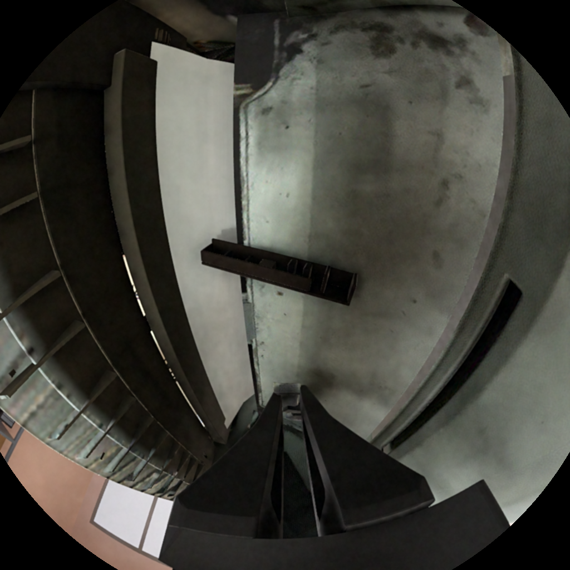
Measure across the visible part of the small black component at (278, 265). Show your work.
Physical span: about 1.3 cm
Edge pixels: (274, 284), (282, 254)
Span in the image = sqrt((282 - 274)^2 + (284 - 254)^2) = 31 px
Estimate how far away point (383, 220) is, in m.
0.070
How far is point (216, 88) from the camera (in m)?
0.071
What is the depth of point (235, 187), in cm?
8.2
